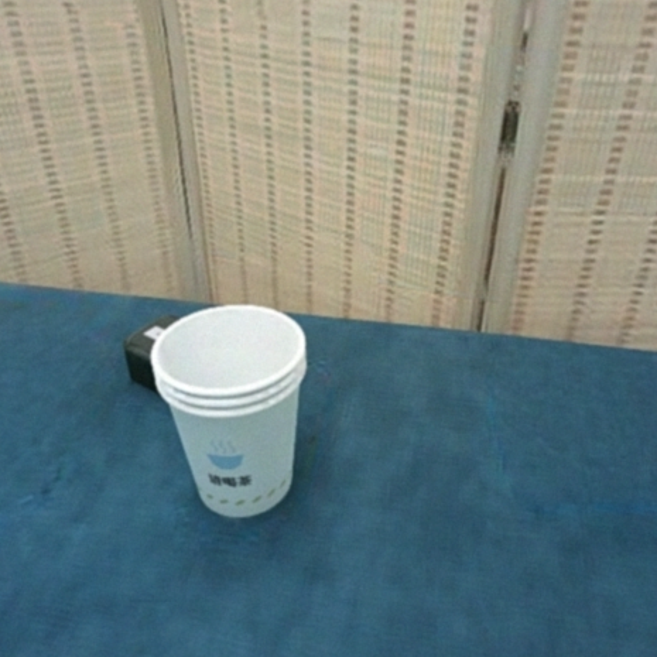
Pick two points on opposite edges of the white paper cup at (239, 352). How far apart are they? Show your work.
Physical size ≈ 7.0 cm
Edge pixels: (151, 352), (303, 352)
Size in pixels = 303 - 151 = 152 px
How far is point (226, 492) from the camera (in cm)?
30.3
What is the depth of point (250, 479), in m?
0.30
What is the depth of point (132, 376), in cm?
40.2
